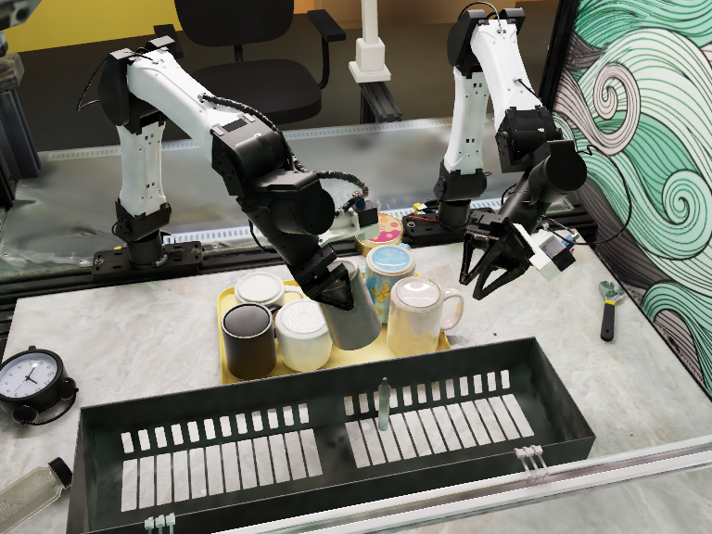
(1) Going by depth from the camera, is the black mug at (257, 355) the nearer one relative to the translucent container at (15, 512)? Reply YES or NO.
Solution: NO.
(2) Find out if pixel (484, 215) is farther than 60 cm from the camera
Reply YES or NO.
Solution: YES.
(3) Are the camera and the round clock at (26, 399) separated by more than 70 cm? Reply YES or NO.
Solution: YES.
